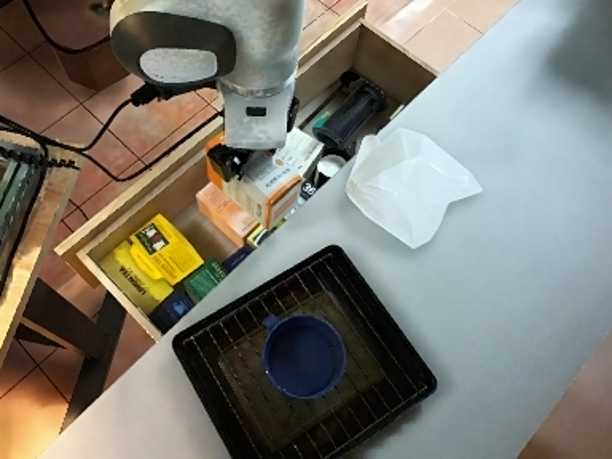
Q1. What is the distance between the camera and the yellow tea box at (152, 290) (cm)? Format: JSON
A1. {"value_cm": 89.8}

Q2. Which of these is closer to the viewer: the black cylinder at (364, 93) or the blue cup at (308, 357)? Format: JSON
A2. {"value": "blue cup"}

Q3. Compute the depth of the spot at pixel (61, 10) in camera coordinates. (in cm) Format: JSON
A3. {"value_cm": 186.0}

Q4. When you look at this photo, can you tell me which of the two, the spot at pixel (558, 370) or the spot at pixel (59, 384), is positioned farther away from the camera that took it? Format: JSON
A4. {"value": "spot at pixel (59, 384)"}

